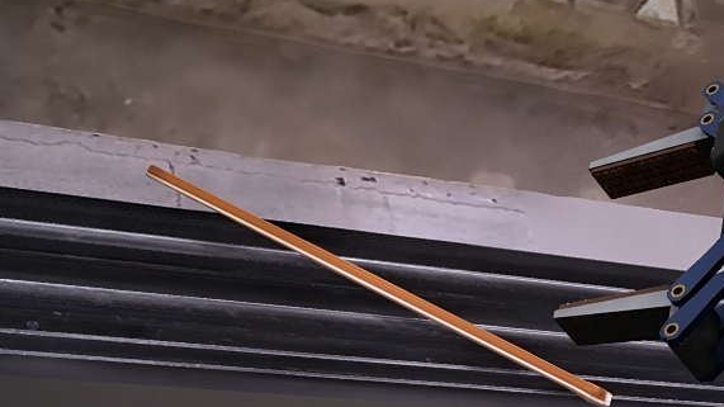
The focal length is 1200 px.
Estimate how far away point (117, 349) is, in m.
0.548
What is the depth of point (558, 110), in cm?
215.1
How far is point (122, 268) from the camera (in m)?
0.577
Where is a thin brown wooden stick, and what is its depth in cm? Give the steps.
Pixel: (590, 392)
Endpoints: (147, 171), (609, 402)
Apparent size = sqrt((609 - 147)^2 + (402 - 171)^2) = 517 px
Actual size: about 26.1 cm
Distance = focal length * actual size / apparent size = 1200 * 26.1 / 517 = 60.6 cm
